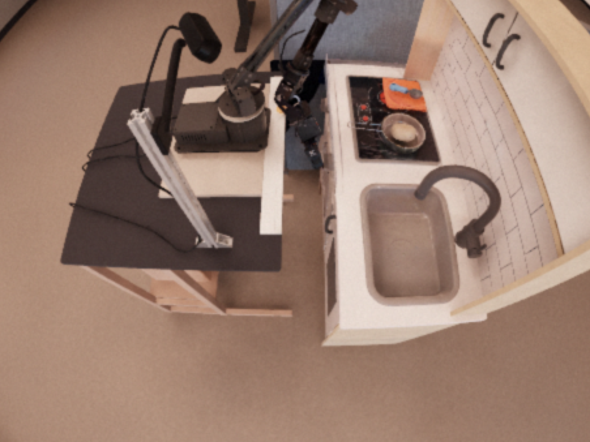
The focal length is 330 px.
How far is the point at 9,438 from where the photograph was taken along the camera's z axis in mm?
880

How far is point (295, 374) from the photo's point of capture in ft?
3.516

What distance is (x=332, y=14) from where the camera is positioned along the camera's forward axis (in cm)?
51.1

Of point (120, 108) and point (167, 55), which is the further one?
point (167, 55)

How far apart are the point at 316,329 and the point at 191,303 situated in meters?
0.449

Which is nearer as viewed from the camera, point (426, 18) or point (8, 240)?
point (426, 18)

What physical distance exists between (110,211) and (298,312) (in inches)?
29.77

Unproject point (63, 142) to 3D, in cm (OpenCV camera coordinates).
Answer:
(-134.0, -46.8, 156.5)

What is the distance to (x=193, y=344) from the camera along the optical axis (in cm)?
111.7

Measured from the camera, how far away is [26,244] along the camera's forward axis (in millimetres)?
1297

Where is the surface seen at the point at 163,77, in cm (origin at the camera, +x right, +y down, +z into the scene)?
(-77.3, -85.7, 173.9)

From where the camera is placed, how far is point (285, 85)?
0.634 m

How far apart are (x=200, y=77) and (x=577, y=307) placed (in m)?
1.786

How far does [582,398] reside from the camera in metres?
0.936

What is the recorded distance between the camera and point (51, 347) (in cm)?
108.9

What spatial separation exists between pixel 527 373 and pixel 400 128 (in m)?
1.153

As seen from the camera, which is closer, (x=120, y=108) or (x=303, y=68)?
(x=303, y=68)

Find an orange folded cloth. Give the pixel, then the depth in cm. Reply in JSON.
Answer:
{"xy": [402, 98], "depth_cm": 74.1}
